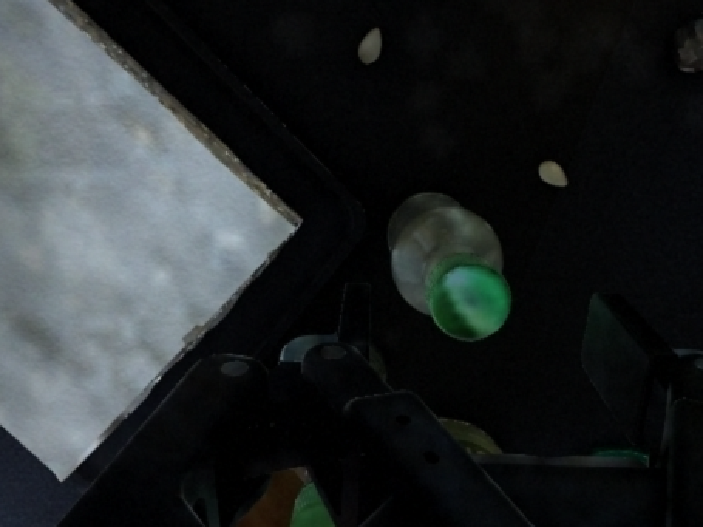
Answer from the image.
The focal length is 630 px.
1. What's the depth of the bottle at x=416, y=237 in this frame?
Roughly 0.252 meters from the viewpoint.
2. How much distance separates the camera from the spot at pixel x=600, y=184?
Roughly 0.352 meters.
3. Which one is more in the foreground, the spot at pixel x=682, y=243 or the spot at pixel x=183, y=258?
The spot at pixel x=183, y=258, I think.
